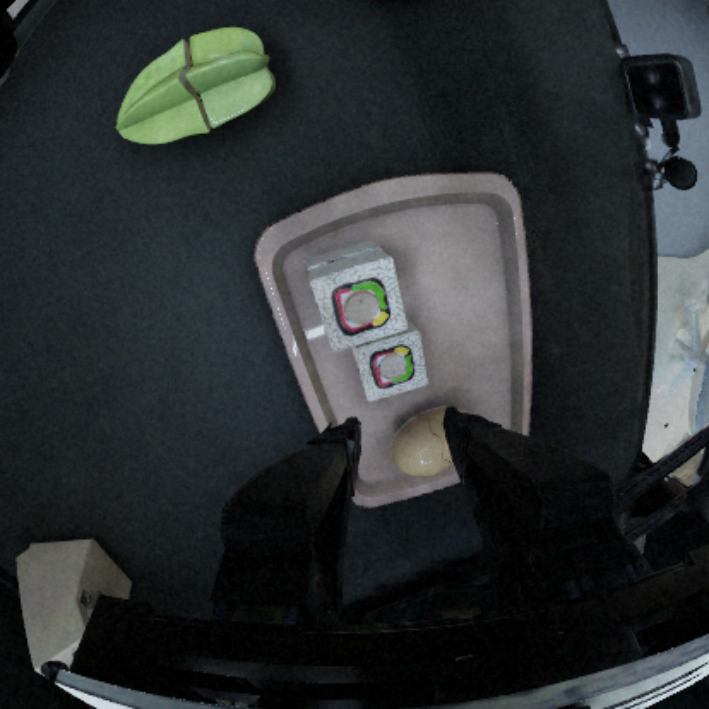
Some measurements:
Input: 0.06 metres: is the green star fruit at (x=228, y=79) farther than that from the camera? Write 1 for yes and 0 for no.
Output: 1
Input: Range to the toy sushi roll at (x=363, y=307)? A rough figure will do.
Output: Maybe 0.17 metres.
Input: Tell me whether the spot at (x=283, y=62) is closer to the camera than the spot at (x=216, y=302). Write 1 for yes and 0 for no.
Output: 1
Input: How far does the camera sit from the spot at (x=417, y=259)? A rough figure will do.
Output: Estimated at 0.21 metres.
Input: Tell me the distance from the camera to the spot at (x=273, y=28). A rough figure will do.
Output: Around 0.14 metres.
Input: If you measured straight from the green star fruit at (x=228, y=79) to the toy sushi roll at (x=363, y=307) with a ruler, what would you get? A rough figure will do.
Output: That's roughly 0.12 metres.
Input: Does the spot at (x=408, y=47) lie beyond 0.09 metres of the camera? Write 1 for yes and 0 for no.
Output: 1
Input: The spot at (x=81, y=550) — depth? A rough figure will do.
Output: Estimated at 0.24 metres.
